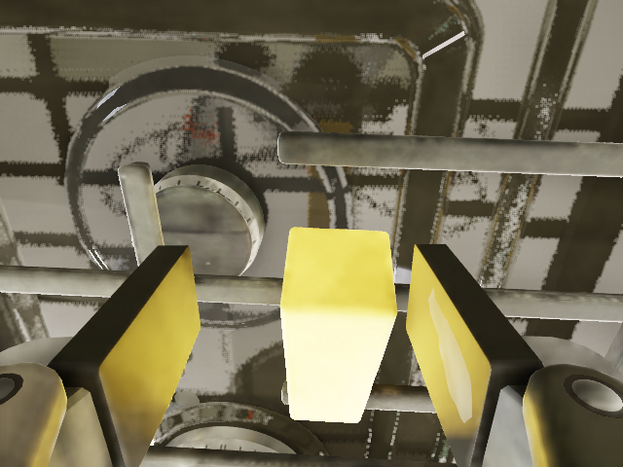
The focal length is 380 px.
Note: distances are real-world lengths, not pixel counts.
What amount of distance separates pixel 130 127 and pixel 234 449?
199mm

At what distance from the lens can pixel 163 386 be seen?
65mm

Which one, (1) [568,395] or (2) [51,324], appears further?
(2) [51,324]

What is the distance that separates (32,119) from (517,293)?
211mm

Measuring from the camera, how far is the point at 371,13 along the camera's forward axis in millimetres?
135

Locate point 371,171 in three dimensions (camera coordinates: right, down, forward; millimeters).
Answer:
(28, -29, 174)

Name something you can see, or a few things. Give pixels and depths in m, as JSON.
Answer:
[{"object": "stove grate", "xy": [474, 158], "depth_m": 0.104}, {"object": "yellow block", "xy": [342, 282], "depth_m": 0.089}]

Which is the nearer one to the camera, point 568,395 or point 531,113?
point 568,395

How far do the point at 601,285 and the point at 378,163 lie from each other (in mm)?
126

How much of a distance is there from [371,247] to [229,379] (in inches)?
7.07

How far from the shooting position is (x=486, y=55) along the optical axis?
13.3 centimetres

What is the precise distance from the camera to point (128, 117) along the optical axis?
6.33 inches

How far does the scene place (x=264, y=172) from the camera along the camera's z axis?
170 millimetres

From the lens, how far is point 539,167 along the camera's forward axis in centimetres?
10.5

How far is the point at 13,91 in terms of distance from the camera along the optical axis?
16.4 centimetres

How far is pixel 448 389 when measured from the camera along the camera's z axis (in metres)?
0.06

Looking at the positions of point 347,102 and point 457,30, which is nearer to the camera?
point 457,30

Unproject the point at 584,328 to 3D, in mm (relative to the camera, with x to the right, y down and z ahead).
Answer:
(125, 43, 172)
